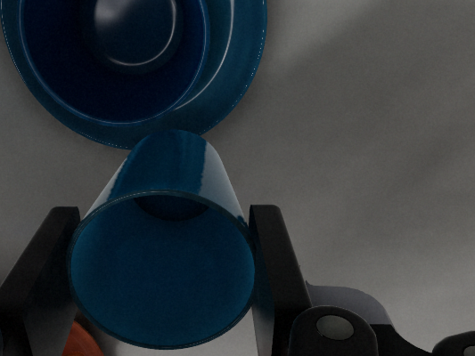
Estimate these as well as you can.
* **object width the small blue cup at column 153, row 294:** 0.040 m
* **range to the small blue cup at column 153, row 294:** 0.122 m
